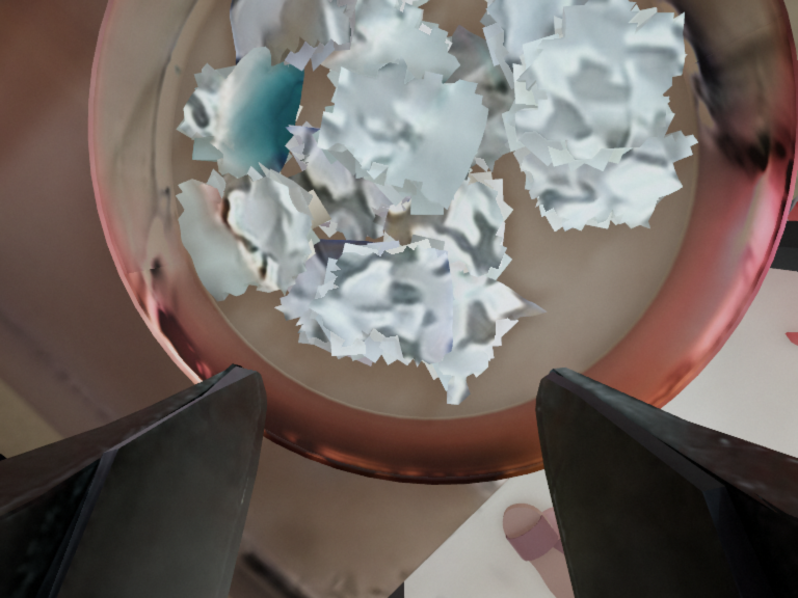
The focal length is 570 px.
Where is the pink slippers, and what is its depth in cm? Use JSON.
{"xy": [523, 522], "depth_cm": 110.7}
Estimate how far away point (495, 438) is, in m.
0.278
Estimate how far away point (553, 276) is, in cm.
30.7
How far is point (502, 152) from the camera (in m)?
0.286
